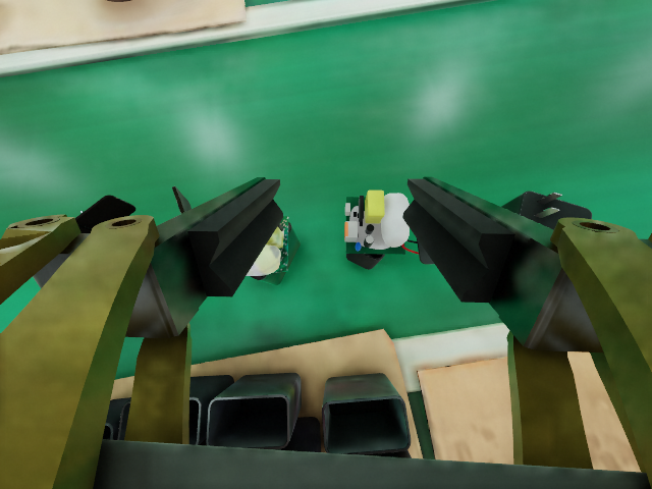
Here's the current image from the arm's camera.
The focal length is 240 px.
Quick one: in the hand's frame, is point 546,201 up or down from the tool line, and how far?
19mm down.
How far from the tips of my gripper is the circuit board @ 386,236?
Roughly 62mm.
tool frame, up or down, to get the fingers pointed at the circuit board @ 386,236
Down.
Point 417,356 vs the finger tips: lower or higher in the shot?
Lower.
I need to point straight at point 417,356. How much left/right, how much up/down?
70mm to the right, 146mm down.
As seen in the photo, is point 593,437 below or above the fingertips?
Below.
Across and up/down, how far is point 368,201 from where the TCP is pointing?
20mm to the right, 16mm down.
